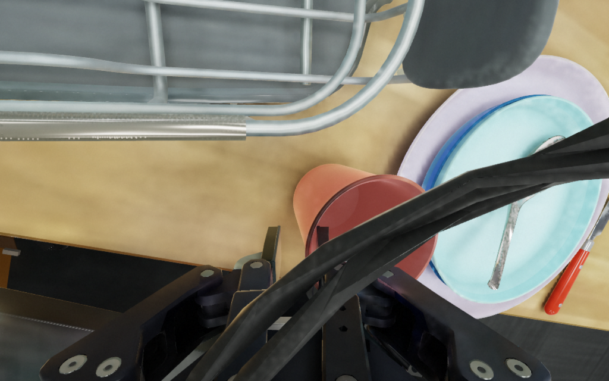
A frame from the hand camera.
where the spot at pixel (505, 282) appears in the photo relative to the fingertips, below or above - below
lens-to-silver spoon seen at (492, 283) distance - 219 millimeters
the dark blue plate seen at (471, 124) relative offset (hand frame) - 131 millimeters to the right, then 59 millimeters up, then 81 millimeters forward
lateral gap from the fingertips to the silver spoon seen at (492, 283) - 141 millimeters to the right
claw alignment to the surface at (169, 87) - 72 millimeters to the left, then 85 millimeters up
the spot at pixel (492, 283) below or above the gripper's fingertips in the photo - below
